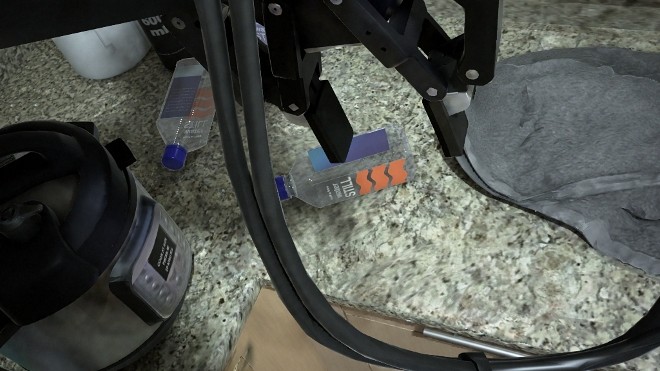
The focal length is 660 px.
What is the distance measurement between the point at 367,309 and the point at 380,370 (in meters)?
0.348

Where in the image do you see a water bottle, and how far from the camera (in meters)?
[315,176], 0.801 meters

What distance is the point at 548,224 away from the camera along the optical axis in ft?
2.490

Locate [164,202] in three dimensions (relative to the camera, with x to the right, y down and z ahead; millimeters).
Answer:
(-229, 24, 909)

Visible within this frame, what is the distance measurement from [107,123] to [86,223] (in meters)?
0.456

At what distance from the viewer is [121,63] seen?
108.2 cm

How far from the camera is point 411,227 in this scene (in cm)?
79.8

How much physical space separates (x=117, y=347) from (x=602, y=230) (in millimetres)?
544

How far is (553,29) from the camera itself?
3.074ft

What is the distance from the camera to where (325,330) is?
150 millimetres

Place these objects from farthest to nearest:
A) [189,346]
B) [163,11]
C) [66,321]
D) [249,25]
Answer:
1. [189,346]
2. [66,321]
3. [163,11]
4. [249,25]

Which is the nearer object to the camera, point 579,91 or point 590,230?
point 590,230

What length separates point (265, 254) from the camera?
0.445 feet

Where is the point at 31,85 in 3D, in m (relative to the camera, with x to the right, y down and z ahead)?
(-0.515, -0.173, 1.134)

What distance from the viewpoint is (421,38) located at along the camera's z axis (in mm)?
271

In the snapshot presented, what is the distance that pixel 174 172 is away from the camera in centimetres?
93.8

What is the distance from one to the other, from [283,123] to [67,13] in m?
0.793

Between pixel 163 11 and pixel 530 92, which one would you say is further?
pixel 530 92
